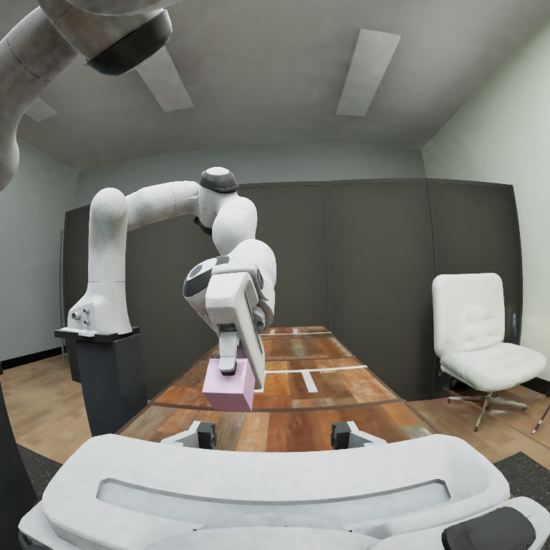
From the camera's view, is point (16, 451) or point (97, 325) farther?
point (97, 325)

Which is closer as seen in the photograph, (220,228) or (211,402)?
(211,402)

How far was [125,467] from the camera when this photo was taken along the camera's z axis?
0.093 m

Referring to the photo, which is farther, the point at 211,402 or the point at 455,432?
the point at 455,432

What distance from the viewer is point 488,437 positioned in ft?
3.820

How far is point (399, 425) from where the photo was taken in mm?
448

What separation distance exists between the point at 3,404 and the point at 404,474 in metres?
0.504

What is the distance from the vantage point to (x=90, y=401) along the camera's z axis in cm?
60.9

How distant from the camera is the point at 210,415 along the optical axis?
1.763 feet

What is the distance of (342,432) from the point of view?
0.152m

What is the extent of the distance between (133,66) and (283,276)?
76.92 inches

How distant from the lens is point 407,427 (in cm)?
43.3

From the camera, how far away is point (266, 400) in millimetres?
627

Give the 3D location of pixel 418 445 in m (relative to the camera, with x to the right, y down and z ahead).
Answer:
(0.072, 0.086, 0.111)

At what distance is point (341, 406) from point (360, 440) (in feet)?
1.571

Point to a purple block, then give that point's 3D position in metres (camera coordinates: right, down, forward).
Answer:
(218, 388), at (-0.064, 0.129, 0.299)

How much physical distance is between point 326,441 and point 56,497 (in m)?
0.451

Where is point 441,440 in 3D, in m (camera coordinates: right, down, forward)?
(0.087, 0.086, 0.111)

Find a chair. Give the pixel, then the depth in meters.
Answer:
(462, 335), 1.604 meters
